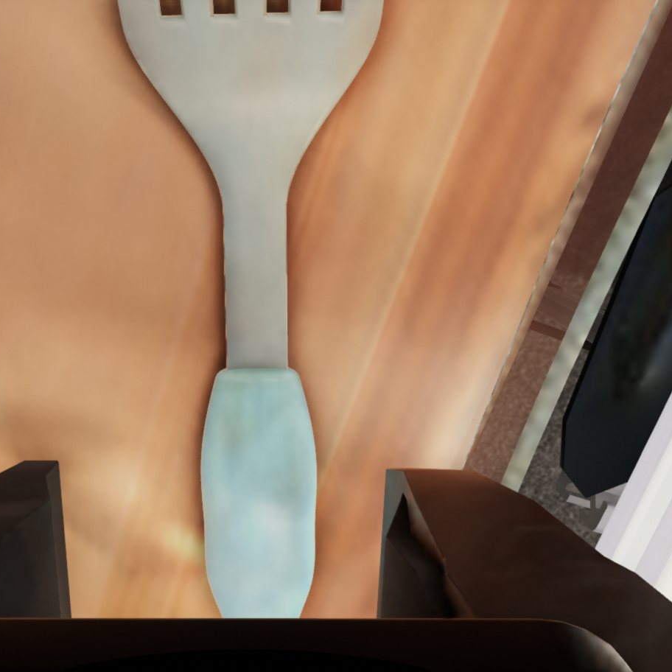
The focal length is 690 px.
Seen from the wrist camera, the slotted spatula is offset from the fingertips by 0.8 cm right.
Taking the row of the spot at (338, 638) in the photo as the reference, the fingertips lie above it.
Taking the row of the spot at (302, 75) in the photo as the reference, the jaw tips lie below it.
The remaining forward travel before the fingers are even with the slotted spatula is 2.0 cm.
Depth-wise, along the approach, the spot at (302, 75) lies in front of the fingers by 2.1 cm.
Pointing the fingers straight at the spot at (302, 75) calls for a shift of 1.0 cm right and 5.7 cm up.
